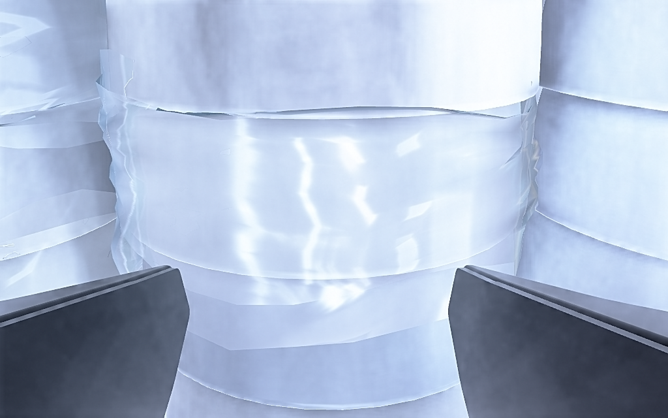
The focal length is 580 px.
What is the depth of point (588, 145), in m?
0.152
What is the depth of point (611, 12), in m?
0.138
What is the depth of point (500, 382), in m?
0.071
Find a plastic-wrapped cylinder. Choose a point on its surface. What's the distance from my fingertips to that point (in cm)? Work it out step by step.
Where the fingertips would meet: at (318, 287), depth ≈ 9.6 cm
Plastic-wrapped cylinder: at (433, 187), depth ≈ 11.5 cm
Forward = object depth - fingertip depth = 11.5 - 9.6 = 1.9 cm
Right of the fingertips ≈ 2.2 cm
Down from the fingertips ≈ -1.7 cm
Total distance = √(forward² + right² + down²) = √(1.9² + 2.2² + (-1.7)²) = 3.4 cm
